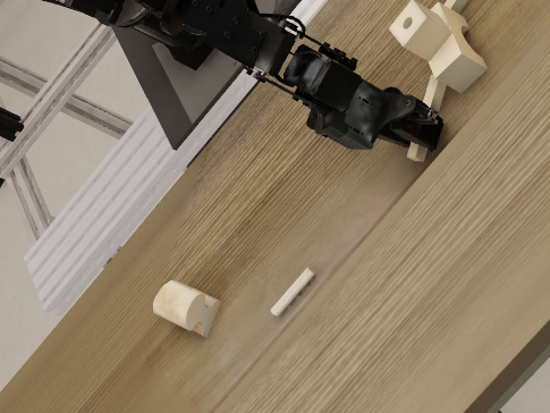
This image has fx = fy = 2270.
The depth of the point at (380, 16) is 1.9 m.
Looking at the light wooden block seen at (187, 313) and the point at (490, 280), what sits nearer the lens is the point at (490, 280).
The camera is separated from the point at (445, 61) by 1.7 m.
Between the point at (69, 371) and the light wooden block seen at (187, 313), the distance is 0.2 m.
